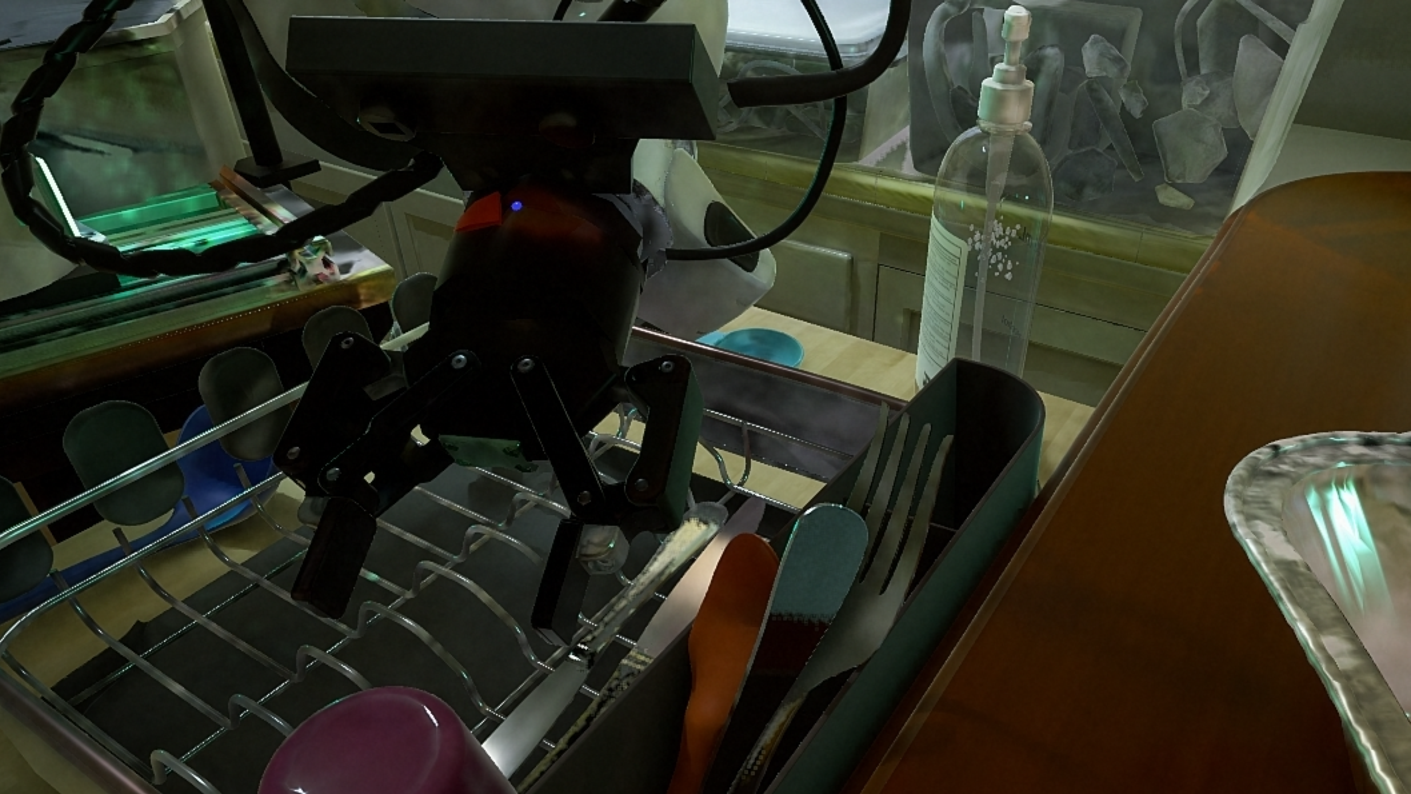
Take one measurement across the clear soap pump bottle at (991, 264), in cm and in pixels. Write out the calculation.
True size ≈ 7.8 cm
Opposite edges: (926, 258), (1041, 270)
Apparent size = sqrt((1041 - 926)^2 + (270 - 258)^2) = 116 px
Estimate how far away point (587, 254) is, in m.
0.340
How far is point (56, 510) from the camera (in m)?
0.391
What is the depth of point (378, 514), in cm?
33.8
